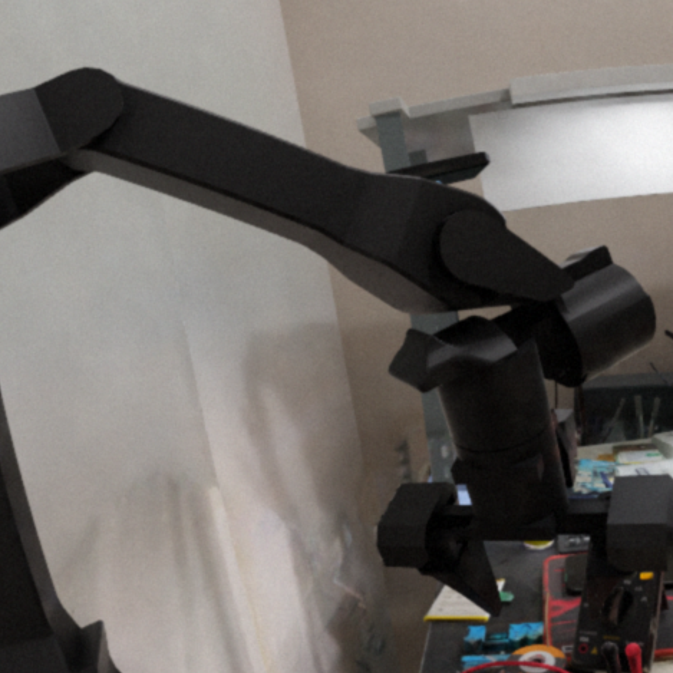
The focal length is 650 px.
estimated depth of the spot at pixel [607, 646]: 38.8 cm.
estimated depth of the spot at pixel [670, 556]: 29.6 cm.
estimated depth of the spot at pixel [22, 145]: 24.3 cm.
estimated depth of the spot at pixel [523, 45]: 142.9 cm.
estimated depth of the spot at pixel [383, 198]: 29.4 cm.
